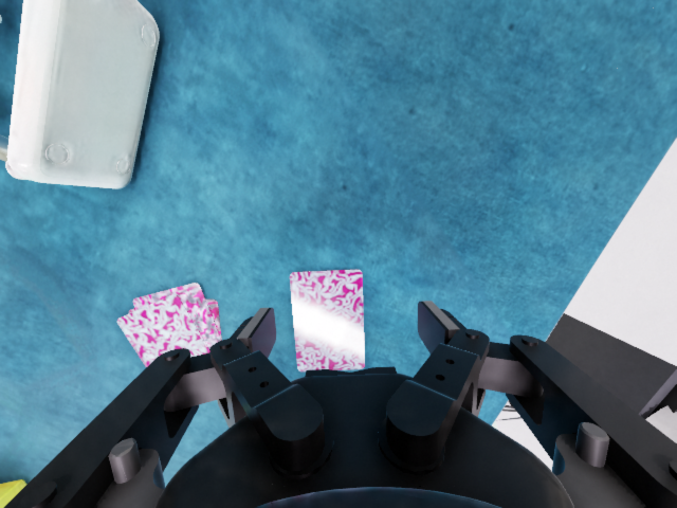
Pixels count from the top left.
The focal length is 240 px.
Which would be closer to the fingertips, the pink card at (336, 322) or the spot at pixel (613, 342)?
The pink card at (336, 322)
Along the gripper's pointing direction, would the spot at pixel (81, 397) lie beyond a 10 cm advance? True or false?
False
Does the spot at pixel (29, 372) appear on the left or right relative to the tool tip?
Left
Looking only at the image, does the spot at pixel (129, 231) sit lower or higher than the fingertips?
Higher
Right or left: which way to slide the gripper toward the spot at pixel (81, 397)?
Left
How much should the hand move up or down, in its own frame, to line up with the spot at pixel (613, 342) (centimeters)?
Down: 7.5 cm
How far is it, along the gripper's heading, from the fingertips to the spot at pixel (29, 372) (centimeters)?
Roughly 4.6 cm
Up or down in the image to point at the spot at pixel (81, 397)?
Down
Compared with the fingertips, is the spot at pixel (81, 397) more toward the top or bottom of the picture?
Bottom
